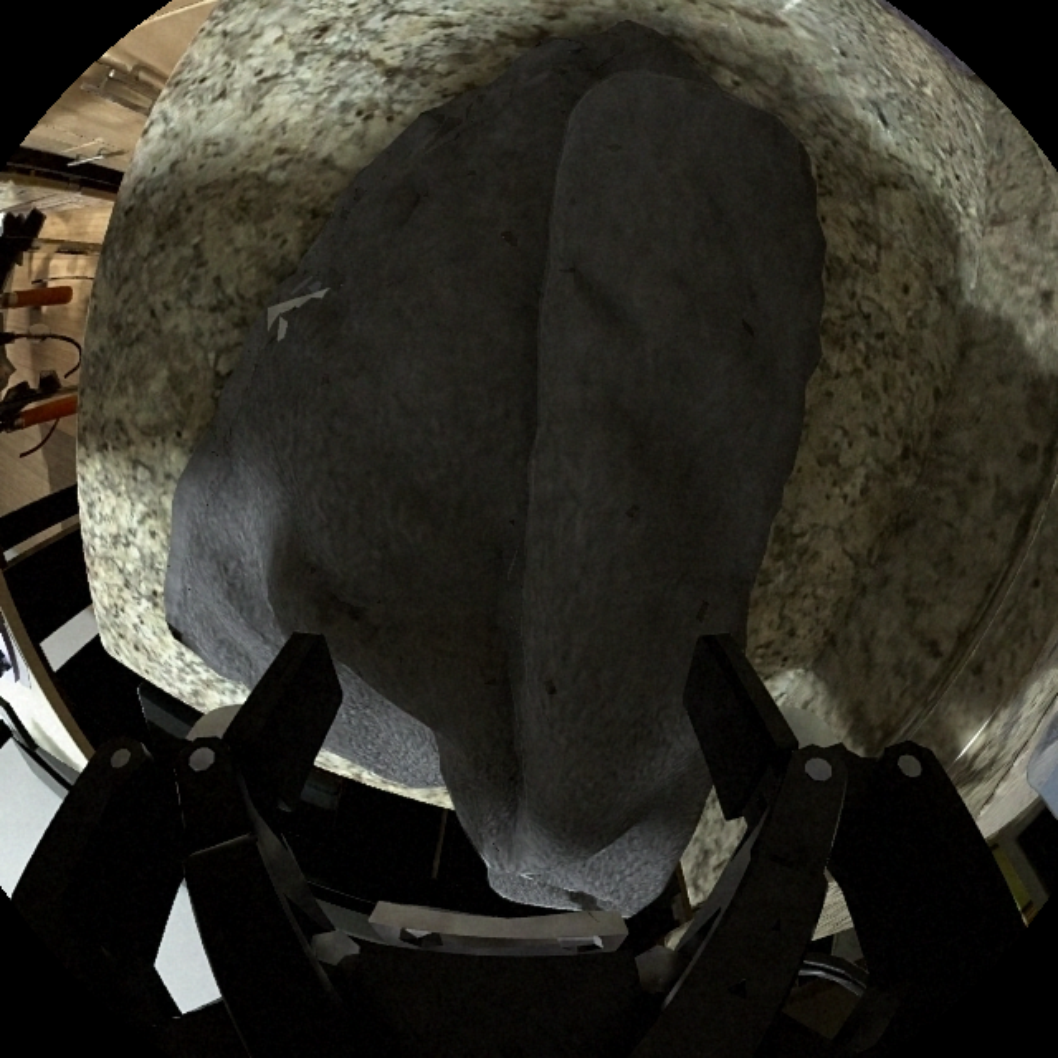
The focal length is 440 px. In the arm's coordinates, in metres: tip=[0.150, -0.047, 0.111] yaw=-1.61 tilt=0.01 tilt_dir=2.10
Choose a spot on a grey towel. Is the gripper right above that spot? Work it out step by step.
Grey towel: at (552, 415)
Going straight down, the gripper lands at: (513, 580)
Offset right in the picture ≈ 0.012 m
Offset up in the picture ≈ 0.055 m
Picture right, in the arm's axes = (cos(yaw), sin(yaw)) = (cos(-1.61), sin(-1.61)) = (-0.039, -0.999)
Picture up, in the arm's axes = (-sin(yaw), cos(yaw)) = (0.999, -0.039)
Move = offset right × picture right + offset up × picture up = 0.012 × (-0.039, -0.999) + 0.055 × (0.999, -0.039) = (0.054, -0.014) m
New position = tip + move = (0.150, -0.047) + (0.054, -0.014) = (0.204, -0.061) m
Distance to move = √(0.054² + (-0.014)²) = 0.056 m
Lined up (within 0.02 m)? 0.056 ≥ 0.02, so no
